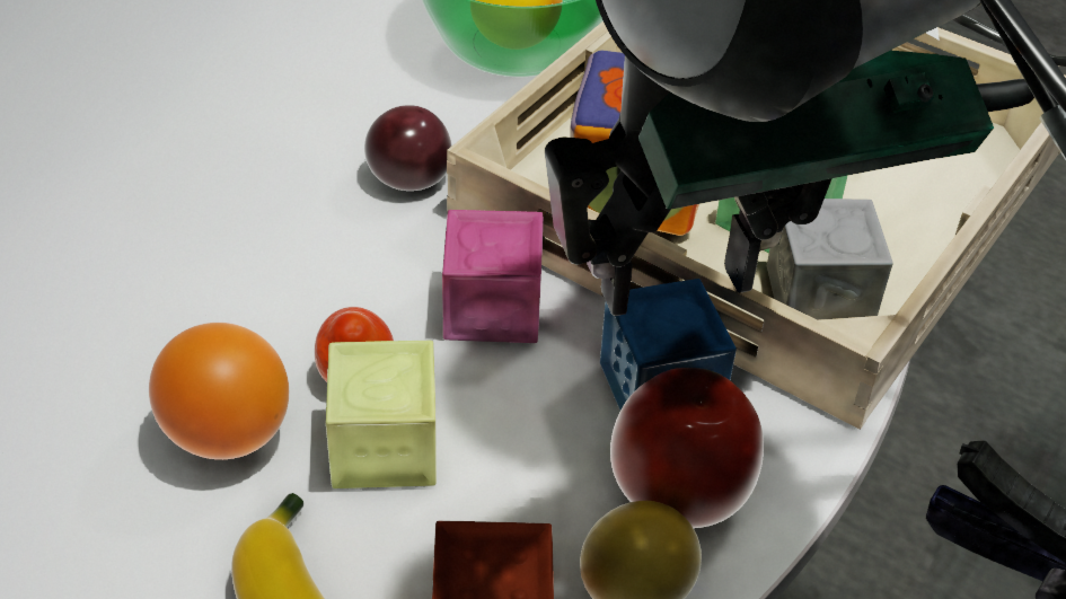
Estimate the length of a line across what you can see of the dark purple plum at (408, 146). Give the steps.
Real size: about 5.3 cm
Edges: (408, 104), (408, 190)
Apparent size = 190 - 104 = 86 px
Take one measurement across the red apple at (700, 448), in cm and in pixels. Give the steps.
Real size: about 7.4 cm
Edges: (619, 414), (760, 473)
Apparent size = sqrt((760 - 619)^2 + (473 - 414)^2) = 153 px
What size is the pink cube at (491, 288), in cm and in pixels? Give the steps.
Real size: about 7.4 cm
Edges: (489, 341), (494, 211)
Apparent size = sqrt((494 - 489)^2 + (341 - 211)^2) = 130 px
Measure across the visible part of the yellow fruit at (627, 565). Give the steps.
Real size: about 5.8 cm
Edges: (585, 587), (695, 532)
Apparent size = sqrt((695 - 585)^2 + (587 - 532)^2) = 123 px
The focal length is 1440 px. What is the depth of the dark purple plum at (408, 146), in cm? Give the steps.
Depth = focal length * real size / apparent size = 1440 * 5.3 / 86 = 88.7 cm
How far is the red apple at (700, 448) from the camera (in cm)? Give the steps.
Depth = focal length * real size / apparent size = 1440 * 7.4 / 153 = 69.6 cm
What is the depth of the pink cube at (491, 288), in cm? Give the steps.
Depth = focal length * real size / apparent size = 1440 * 7.4 / 130 = 82.0 cm
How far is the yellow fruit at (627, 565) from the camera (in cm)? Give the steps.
Depth = focal length * real size / apparent size = 1440 * 5.8 / 123 = 67.9 cm
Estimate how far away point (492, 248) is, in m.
0.799
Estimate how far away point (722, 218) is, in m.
0.877
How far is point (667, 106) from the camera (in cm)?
54.8
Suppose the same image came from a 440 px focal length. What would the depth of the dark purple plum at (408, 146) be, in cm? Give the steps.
Depth = focal length * real size / apparent size = 440 * 5.3 / 86 = 27.1 cm
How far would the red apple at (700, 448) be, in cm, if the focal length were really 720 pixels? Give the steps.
Depth = focal length * real size / apparent size = 720 * 7.4 / 153 = 34.8 cm
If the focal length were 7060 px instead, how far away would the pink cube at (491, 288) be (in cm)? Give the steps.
Depth = focal length * real size / apparent size = 7060 * 7.4 / 130 = 401.9 cm
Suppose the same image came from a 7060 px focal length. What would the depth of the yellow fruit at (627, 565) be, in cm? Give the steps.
Depth = focal length * real size / apparent size = 7060 * 5.8 / 123 = 332.9 cm
